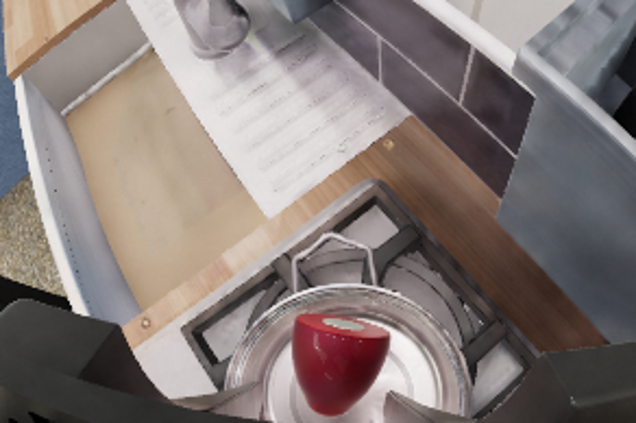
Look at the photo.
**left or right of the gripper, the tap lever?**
left

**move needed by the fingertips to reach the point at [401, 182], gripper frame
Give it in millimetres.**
41 to the right, 39 up, 125 forward

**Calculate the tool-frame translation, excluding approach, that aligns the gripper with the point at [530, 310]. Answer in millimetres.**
110 to the right, 14 down

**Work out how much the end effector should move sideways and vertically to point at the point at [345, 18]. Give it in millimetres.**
7 to the right, 134 up

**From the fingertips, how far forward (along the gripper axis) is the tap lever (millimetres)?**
154

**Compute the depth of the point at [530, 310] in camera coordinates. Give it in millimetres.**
202

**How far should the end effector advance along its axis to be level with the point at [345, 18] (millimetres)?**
170

